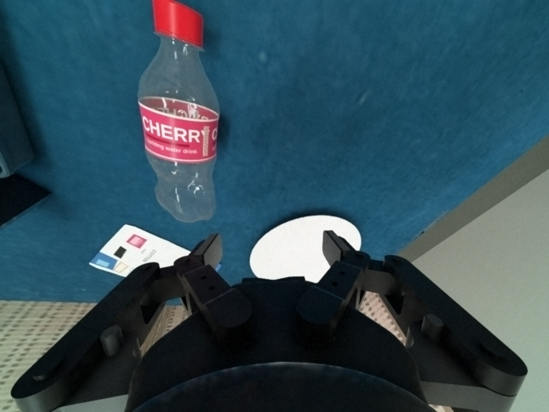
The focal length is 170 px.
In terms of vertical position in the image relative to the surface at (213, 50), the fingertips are further down.
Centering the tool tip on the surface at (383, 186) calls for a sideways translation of 17.4 cm right.
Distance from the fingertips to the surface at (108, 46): 20.8 cm.
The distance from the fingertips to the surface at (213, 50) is 17.2 cm.
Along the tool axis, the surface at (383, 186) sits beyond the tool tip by 12.4 cm.
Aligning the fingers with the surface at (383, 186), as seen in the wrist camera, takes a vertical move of 2.9 cm up.
